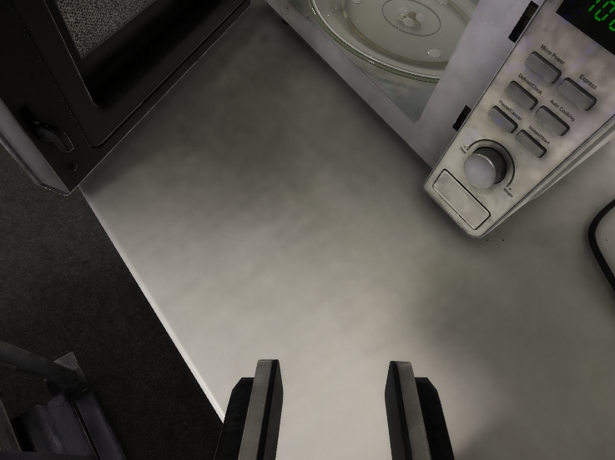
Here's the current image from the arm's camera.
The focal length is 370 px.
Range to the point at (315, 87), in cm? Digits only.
43.8

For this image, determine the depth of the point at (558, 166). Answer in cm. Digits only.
25.6

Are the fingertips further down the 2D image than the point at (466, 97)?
yes

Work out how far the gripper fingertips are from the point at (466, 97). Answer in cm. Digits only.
28.4

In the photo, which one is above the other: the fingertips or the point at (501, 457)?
the fingertips

